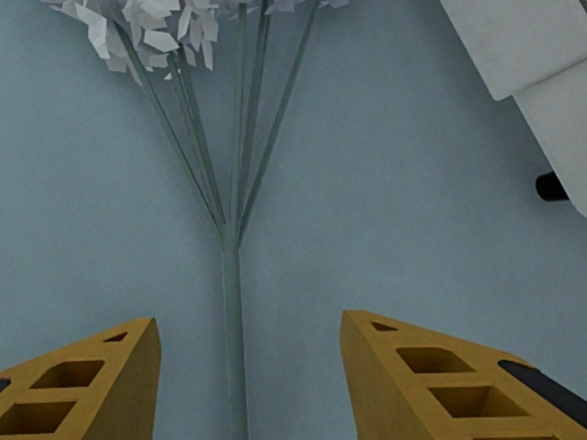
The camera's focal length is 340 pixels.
Estimate the distance between the camera and point (577, 54).
The depth is 15.6 cm.
Point (110, 9) is it farther from camera than point (118, 395)?
Yes
How much more remote from the camera is point (463, 25) than point (251, 93)?
My estimate is 6.5 cm.
Which object has the greater depth, point (235, 319) or point (568, 37)?
Point (568, 37) is the more distant one.
Point (235, 319) to point (577, 54), how far?
It's about 16.7 cm.
Point (463, 25) is how far from point (110, 9)?
16.4 cm or so.
I want to know how far point (251, 93) is from point (568, 37).
Best guess: 12.9 cm.
